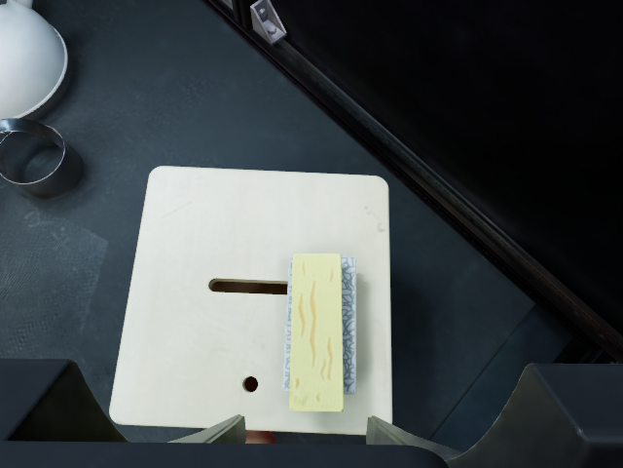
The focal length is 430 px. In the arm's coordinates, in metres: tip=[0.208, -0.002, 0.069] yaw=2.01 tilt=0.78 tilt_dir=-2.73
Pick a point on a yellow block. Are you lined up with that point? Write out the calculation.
Yellow block: at (318, 381)
Where the gripper would land if lowered straight down: (304, 408)
Error right in the picture ≈ 0.007 m
Error up in the picture ≈ 0.014 m
Picture right, in the arm's axes = (cos(yaw), sin(yaw)) = (cos(2.01), sin(2.01)) = (-0.425, 0.905)
Picture up, in the arm's axes = (-sin(yaw), cos(yaw)) = (-0.905, -0.425)
Move = error right × picture right + error up × picture up = 0.007 × (-0.425, 0.905) + 0.014 × (-0.905, -0.425) = (-0.016, 0.000) m
Goal = tip + move = (0.208, -0.002) + (-0.016, 0.000) = (0.192, -0.002) m
Distance to move = √((-0.016)² + 0.000²) = 0.016 m
Lined up (within 0.02 m)? 0.016 < 0.02, so yes
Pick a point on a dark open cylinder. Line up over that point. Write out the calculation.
Dark open cylinder: at (62, 177)
Where the gripper would land if lowered straight down: (304, 408)
Error right in the picture ≈ -0.206 m
Error up in the picture ≈ 0.174 m
Picture right, in the arm's axes = (cos(yaw), sin(yaw)) = (cos(2.01), sin(2.01)) = (-0.425, 0.905)
Picture up, in the arm's axes = (-sin(yaw), cos(yaw)) = (-0.905, -0.425)
Move = error right × picture right + error up × picture up = -0.206 × (-0.425, 0.905) + 0.174 × (-0.905, -0.425) = (-0.070, -0.260) m
Goal = tip + move = (0.208, -0.002) + (-0.070, -0.260) = (0.138, -0.262) m
Distance to move = √((-0.070)² + (-0.260)²) = 0.269 m
Already lined up (within 0.02 m)? 0.269 ≥ 0.02, so no
